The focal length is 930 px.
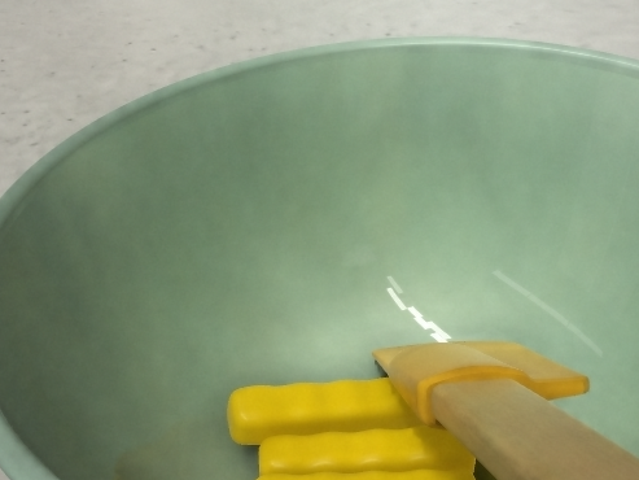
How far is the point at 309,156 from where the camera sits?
0.799 feet

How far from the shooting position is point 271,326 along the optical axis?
24.3 centimetres

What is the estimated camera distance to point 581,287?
0.235 meters

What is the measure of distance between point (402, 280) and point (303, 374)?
3.7cm

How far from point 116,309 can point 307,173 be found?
6.4 cm

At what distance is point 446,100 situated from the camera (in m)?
0.240

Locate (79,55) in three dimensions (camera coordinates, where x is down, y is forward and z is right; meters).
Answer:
(-0.094, 0.475, -0.122)

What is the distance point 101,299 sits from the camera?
8.15 inches

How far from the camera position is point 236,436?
21.7 cm

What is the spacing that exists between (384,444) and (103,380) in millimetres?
65

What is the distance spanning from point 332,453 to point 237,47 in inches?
11.78

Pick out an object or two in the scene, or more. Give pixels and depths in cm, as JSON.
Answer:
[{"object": "spatula", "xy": [524, 435], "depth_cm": 13.3}]

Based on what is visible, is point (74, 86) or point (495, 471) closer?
point (495, 471)

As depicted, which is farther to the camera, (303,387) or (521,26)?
(521,26)

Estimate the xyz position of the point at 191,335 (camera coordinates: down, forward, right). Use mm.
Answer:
(23, 229, -31)

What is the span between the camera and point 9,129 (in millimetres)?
410

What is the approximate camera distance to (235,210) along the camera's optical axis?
23.8 cm

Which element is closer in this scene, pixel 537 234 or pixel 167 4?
pixel 537 234
